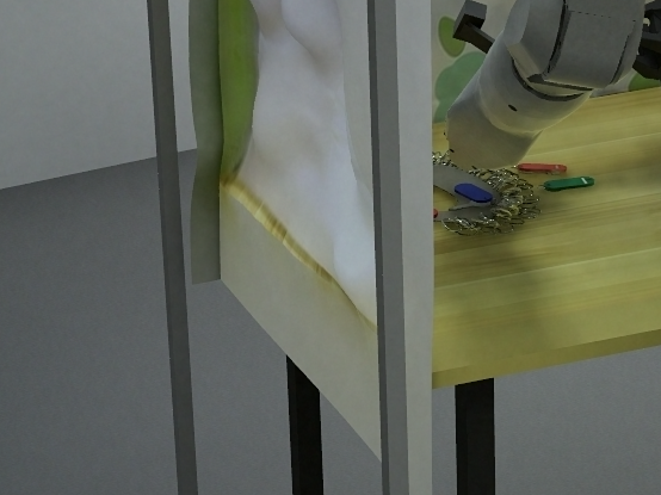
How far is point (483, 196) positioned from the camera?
309.7 centimetres

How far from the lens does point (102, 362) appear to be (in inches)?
177.64

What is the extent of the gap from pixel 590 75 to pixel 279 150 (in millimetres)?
627

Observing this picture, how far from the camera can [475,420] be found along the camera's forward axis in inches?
110.21

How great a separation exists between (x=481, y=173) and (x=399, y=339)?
1.817 feet

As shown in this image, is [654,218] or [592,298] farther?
[654,218]

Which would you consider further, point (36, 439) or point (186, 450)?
point (36, 439)

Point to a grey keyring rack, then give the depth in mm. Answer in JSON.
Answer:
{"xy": [457, 175], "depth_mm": 3176}

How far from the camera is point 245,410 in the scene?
14.206 feet

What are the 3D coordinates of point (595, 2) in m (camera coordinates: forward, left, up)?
(2.476, -0.235, 0.217)

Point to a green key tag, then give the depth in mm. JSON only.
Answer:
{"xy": [581, 183], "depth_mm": 3144}

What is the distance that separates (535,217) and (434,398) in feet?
4.286

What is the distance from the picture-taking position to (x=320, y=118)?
2.991 metres

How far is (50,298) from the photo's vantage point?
15.588 ft

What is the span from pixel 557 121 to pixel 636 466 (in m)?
1.470

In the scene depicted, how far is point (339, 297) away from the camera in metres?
2.939

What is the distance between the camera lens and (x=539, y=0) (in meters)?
2.515

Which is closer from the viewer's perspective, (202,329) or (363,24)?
(363,24)

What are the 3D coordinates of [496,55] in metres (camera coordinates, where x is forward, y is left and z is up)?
(2.686, -0.160, 0.185)
